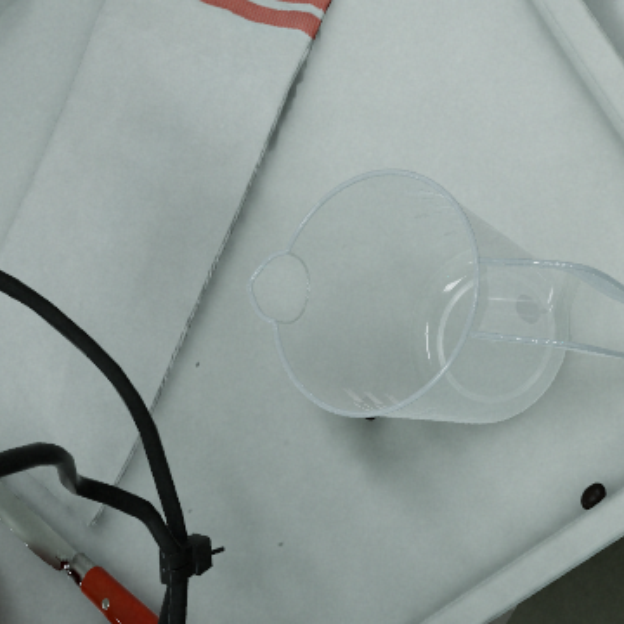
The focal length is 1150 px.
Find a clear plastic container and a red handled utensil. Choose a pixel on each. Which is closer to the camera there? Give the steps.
Clear plastic container: at (356, 300), depth ≈ 42.6 cm
Red handled utensil: at (97, 578), depth ≈ 51.1 cm
Comparison: 42.6 < 51.1
Closer to the camera: clear plastic container
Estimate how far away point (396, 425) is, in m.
0.458
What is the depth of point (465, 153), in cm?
46.7
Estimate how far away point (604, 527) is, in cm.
37.9
